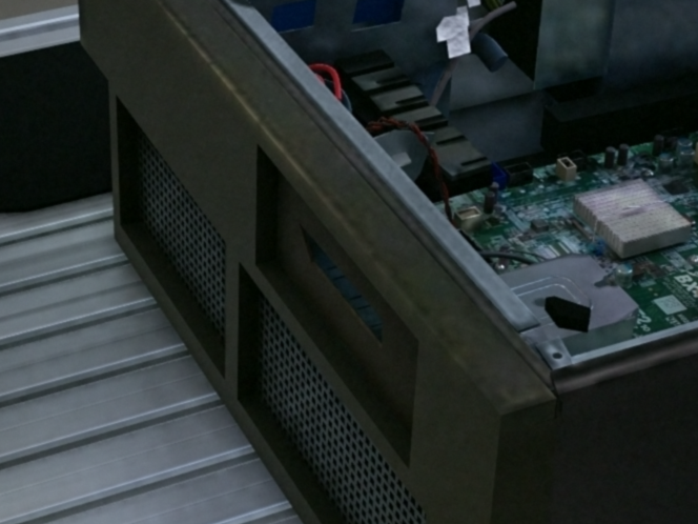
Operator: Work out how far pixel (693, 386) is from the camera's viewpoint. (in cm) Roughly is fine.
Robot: 70
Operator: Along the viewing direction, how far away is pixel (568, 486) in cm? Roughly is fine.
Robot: 70
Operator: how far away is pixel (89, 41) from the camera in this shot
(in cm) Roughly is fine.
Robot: 99
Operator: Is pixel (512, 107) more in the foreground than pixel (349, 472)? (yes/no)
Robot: No.
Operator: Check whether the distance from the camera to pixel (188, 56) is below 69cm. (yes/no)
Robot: No.
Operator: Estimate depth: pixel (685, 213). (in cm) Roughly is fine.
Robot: 104
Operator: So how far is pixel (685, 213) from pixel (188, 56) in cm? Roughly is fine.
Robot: 30
